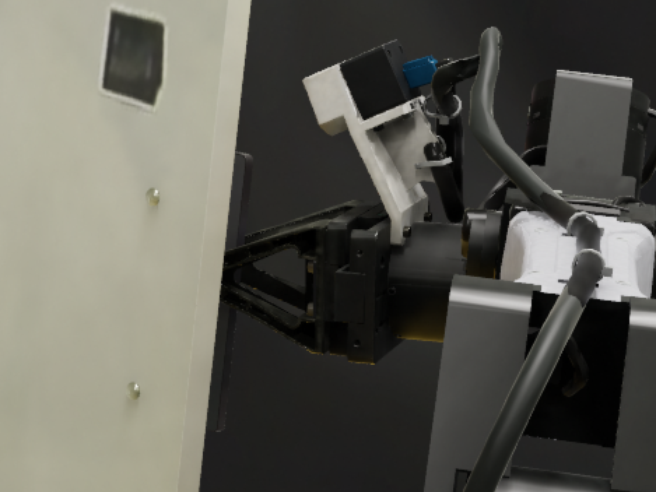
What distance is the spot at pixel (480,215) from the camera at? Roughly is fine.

Around 114 centimetres

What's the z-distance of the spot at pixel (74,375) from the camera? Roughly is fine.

Around 126 centimetres

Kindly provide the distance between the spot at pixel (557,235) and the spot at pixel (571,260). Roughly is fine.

Around 6 centimetres

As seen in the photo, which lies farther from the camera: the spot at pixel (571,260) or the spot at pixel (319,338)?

The spot at pixel (319,338)

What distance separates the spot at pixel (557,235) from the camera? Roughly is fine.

Around 105 centimetres

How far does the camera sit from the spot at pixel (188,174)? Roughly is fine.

Around 120 centimetres

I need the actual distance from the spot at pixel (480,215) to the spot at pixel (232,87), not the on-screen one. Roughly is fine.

Around 14 centimetres

